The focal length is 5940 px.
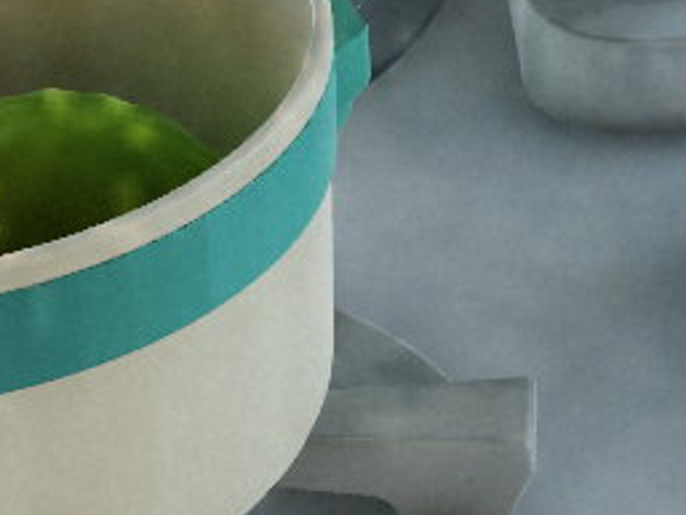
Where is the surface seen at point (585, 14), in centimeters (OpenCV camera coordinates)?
(3.7, -3.7, 91.6)

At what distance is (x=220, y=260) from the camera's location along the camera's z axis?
0.745 meters

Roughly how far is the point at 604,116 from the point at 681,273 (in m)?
0.044

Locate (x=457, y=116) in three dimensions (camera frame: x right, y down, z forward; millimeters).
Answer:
(18, -22, 925)

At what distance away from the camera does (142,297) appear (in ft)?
2.419

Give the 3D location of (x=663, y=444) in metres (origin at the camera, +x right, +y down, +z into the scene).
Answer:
(0.045, 0.026, 0.840)

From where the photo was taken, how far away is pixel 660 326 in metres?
0.868

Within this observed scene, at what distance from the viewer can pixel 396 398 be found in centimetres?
80.6

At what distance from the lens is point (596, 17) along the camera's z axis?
0.915 metres

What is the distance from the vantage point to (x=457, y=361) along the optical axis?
0.863 metres

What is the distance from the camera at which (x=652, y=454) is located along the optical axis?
0.838m

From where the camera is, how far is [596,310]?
87.3 centimetres

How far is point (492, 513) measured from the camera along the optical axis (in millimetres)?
801
